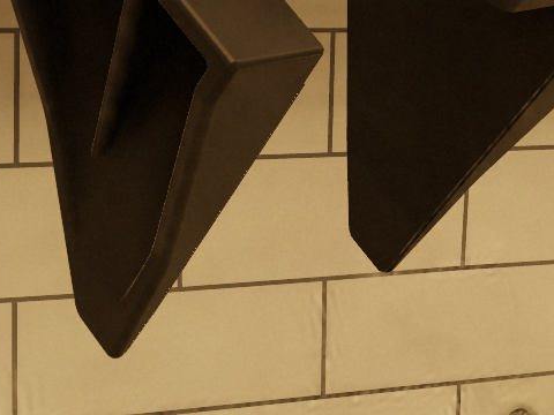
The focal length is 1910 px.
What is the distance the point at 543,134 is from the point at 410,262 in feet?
0.201

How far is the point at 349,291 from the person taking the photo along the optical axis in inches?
22.97

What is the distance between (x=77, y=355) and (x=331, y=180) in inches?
3.71

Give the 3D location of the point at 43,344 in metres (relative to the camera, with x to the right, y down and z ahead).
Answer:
(-0.066, 0.039, 0.540)

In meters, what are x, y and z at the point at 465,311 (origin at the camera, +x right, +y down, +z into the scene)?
(0.060, 0.033, 0.604)

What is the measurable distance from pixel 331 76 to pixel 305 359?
0.282 ft

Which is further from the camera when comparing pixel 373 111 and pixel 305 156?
pixel 305 156

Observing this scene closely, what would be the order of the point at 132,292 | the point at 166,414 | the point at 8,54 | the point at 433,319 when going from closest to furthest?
the point at 132,292 → the point at 8,54 → the point at 166,414 → the point at 433,319

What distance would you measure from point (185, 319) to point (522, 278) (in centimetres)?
11.8

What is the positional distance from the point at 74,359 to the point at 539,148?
167mm

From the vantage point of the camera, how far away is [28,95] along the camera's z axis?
528mm

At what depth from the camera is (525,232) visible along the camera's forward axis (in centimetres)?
61.1

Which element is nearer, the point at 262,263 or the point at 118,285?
the point at 118,285

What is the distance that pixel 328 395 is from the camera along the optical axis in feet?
1.919

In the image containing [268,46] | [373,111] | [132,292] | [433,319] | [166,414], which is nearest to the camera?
[268,46]

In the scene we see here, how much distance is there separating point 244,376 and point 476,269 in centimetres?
8.6

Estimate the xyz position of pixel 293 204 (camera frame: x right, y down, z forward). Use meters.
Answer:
(0.005, -0.001, 0.571)

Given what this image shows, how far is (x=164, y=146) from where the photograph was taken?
31.0cm

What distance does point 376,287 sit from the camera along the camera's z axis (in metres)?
0.588

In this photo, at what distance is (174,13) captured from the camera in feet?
0.910

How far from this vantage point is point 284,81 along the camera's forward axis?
0.937 ft

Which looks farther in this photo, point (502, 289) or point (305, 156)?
point (502, 289)

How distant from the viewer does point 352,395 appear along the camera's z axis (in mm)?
589
